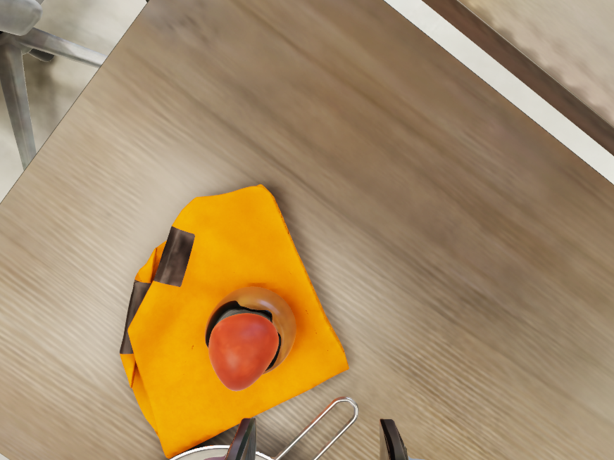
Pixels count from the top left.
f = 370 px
Next: the point at (581, 243) or the red rounded toy at (238, 348), which is closer to the camera?
[A] the red rounded toy at (238, 348)
[B] the point at (581, 243)
Answer: A
Need depth of the grey office chair at (8, 18) from the camera.
[A] 115 cm
[B] 34 cm
[C] 51 cm
[D] 76 cm
Answer: C
Check whether the distance from the camera to the point at (539, 443) exceeds 20 cm.
[A] Yes
[B] No
Answer: A
Does the point at (289, 367) fall at a range of less than 20 cm from the camera?
[A] No
[B] Yes
Answer: A
